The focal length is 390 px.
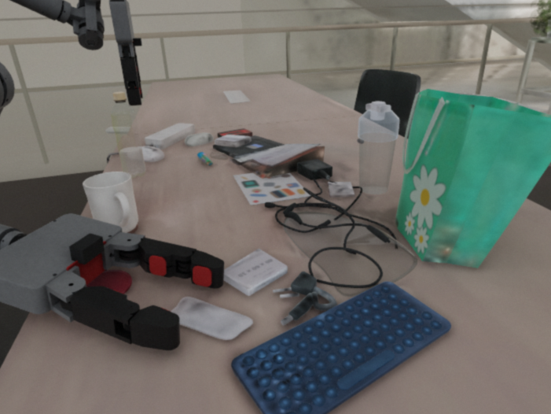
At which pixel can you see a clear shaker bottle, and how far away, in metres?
[369,154], 0.875 metres

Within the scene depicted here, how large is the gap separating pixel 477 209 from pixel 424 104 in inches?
7.90

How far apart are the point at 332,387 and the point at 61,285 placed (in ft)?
1.19

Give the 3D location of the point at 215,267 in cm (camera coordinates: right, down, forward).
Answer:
(-8.8, 9.0, 57.7)

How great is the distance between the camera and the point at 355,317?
0.52m

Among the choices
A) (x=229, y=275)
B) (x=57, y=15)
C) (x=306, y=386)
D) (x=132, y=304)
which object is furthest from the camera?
(x=57, y=15)

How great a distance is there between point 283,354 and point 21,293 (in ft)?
1.14

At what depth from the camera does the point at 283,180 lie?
1015mm

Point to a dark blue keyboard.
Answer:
(362, 334)

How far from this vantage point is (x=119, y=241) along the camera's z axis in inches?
24.13

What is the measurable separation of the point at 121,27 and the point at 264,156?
0.56 m

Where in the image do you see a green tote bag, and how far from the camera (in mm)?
(448, 191), 600 mm

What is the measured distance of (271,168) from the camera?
103.6 centimetres

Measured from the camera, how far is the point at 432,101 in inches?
25.27

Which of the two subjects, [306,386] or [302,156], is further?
[302,156]

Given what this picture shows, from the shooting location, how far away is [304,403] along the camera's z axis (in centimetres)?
41.0

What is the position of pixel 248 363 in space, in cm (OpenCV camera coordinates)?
(-3.1, 18.2, 45.6)

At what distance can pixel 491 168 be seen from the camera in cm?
58.0

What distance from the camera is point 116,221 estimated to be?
0.75 m

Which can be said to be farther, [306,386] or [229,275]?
[229,275]
